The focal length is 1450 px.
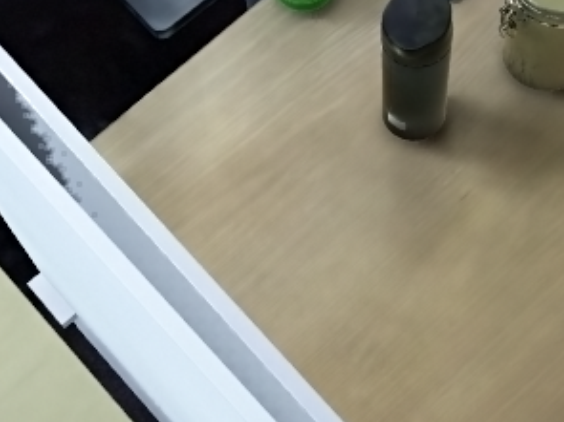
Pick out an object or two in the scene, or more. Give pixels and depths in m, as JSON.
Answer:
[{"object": "black thermos bottle", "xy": [404, 98], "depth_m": 1.380}, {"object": "olive green canister", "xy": [563, 0], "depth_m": 1.334}]

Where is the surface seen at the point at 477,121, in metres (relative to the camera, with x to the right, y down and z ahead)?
(0.197, -0.091, 1.481)

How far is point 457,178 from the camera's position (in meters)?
1.46

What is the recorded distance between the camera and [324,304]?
1422 mm

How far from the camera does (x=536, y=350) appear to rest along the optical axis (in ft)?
4.57

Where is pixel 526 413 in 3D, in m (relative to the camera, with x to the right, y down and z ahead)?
(0.226, 0.187, 1.373)

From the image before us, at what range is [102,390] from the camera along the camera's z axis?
4.610 feet

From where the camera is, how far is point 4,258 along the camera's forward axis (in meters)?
2.27

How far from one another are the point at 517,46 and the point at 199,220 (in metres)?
0.36

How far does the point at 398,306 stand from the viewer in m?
1.42

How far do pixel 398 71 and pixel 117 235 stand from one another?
1.343 feet

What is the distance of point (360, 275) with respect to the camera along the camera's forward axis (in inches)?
56.30

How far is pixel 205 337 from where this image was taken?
1.00 meters
